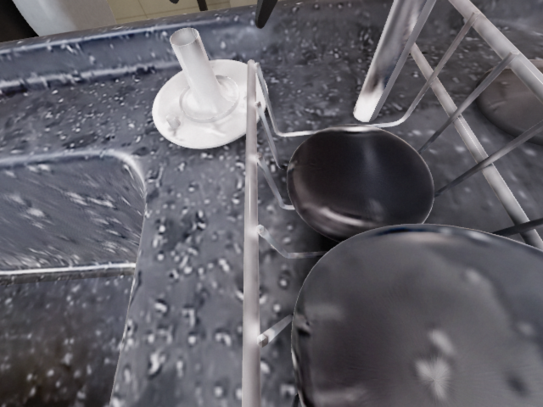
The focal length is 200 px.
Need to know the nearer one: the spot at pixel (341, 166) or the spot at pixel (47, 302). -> The spot at pixel (341, 166) is nearer the lens.
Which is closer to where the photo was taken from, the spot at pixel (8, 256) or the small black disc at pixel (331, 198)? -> the small black disc at pixel (331, 198)
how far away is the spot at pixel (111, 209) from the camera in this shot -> 16.7 centimeters, roughly.
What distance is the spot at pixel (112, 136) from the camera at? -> Estimated at 14.4 centimeters.
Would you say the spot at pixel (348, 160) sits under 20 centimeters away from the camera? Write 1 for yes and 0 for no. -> 1
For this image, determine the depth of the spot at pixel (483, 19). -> About 6.6 centimeters.
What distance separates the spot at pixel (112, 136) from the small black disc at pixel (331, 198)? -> Straight line: 16.4 centimeters.
